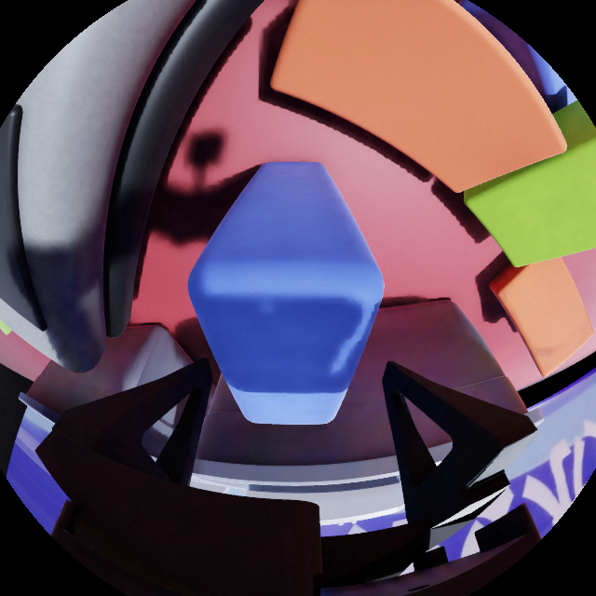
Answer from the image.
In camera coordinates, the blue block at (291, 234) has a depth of 9.4 cm.
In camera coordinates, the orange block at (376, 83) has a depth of 11.7 cm.
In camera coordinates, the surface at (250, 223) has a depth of 10.1 cm.
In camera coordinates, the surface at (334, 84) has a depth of 13.0 cm.
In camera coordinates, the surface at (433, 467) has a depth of 7.1 cm.
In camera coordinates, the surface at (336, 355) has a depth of 9.8 cm.
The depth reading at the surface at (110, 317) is 25.1 cm.
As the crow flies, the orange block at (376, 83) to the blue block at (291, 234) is 14.9 cm.
